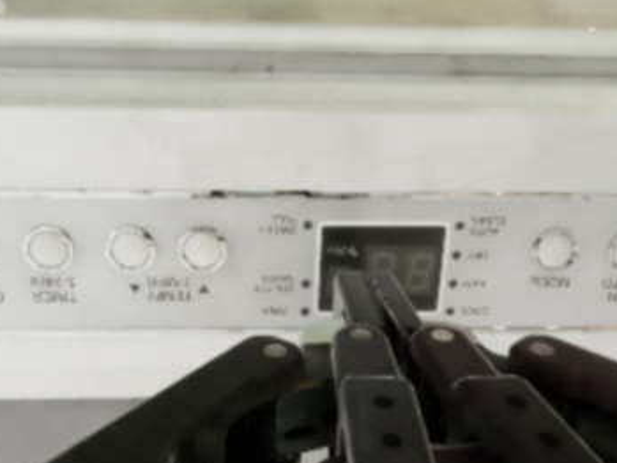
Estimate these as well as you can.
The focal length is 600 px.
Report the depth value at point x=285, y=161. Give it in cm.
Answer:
Around 18.3 cm
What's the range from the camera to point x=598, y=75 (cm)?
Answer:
Around 20.7 cm
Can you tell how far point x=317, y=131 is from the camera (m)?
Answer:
Around 0.181 m
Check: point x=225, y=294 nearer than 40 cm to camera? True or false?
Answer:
True
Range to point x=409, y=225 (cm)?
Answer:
Around 19.4 cm
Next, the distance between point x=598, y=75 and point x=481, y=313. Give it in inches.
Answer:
Around 3.5 in
